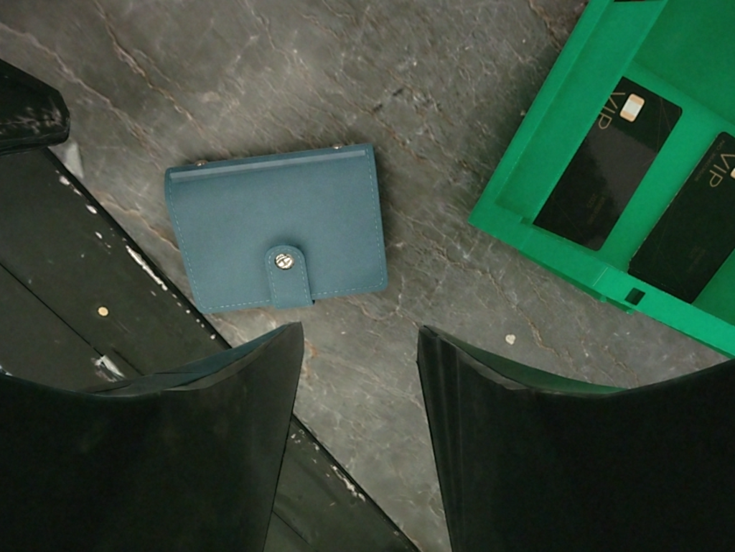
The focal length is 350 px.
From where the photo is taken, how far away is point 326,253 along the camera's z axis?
18.4 cm

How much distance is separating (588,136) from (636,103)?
28 mm

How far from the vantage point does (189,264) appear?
0.182m

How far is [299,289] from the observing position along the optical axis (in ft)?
0.612

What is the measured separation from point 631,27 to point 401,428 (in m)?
0.248

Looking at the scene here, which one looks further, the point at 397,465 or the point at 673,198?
the point at 397,465

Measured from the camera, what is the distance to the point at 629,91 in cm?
18.4

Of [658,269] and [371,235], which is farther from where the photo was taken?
[658,269]

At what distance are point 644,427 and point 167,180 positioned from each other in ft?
0.651

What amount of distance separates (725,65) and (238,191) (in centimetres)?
23.0

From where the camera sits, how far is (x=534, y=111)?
0.161 meters

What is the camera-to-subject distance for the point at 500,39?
178mm

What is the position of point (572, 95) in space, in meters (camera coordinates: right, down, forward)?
(0.090, -0.079, 0.153)

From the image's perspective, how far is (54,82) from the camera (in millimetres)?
174

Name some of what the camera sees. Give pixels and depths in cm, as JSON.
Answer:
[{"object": "blue card holder", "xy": [272, 247], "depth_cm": 17.5}, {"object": "black credit card", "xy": [667, 250], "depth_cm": 21.1}, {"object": "green bin", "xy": [701, 34], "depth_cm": 14.5}]

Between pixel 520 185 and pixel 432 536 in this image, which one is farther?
pixel 432 536

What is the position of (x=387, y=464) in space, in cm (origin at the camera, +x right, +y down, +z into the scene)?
(1.5, 13.9, 25.7)

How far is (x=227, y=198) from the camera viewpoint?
0.568 ft
